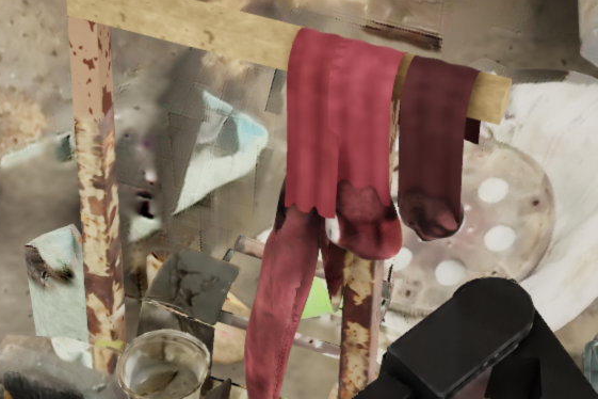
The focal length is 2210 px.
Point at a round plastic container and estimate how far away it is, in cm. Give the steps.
Position in the image: (184, 366)
Endpoints: (116, 364), (209, 364)
Span in pixels = 209 - 116 = 93 px
Real span ≈ 11.4 cm
Depth = focal length * real span / span in pixels = 2210 * 11.4 / 93 = 270.9 cm
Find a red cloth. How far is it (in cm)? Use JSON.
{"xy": [349, 101], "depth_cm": 234.0}
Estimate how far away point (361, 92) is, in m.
2.323
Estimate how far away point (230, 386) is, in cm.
275.6
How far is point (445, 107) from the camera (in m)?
2.299
